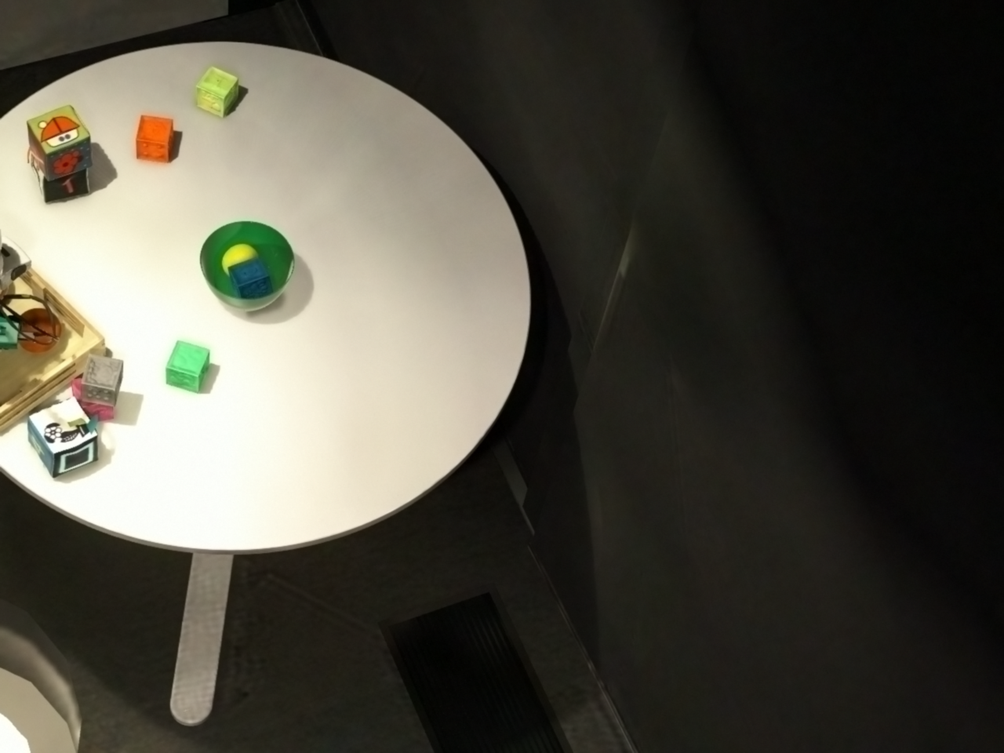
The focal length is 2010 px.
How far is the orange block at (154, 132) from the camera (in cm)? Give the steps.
True span ≈ 7.5 cm
Endpoints: (151, 160), (157, 117)
Apparent span = sqrt((157 - 151)^2 + (160 - 117)^2) = 43 px
Distance = focal length * true span / apparent span = 2010 * 7.5 / 43 = 350.6 cm
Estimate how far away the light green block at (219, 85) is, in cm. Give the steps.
True span ≈ 7.5 cm
Endpoints: (208, 111), (225, 72)
Apparent span = sqrt((225 - 208)^2 + (111 - 72)^2) = 43 px
Distance = focal length * true span / apparent span = 2010 * 7.5 / 43 = 350.6 cm
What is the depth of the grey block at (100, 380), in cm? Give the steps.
True span ≈ 7.6 cm
Endpoints: (96, 403), (106, 356)
Apparent span = sqrt((106 - 96)^2 + (403 - 356)^2) = 48 px
Distance = focal length * true span / apparent span = 2010 * 7.6 / 48 = 318.2 cm
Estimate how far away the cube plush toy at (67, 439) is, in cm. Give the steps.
True span ≈ 10.5 cm
Endpoints: (53, 404), (79, 467)
Apparent span = sqrt((79 - 53)^2 + (467 - 404)^2) = 68 px
Distance = focal length * true span / apparent span = 2010 * 10.5 / 68 = 310.4 cm
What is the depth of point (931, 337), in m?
2.336
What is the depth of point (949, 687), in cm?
255.6
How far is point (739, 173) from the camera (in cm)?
264.9
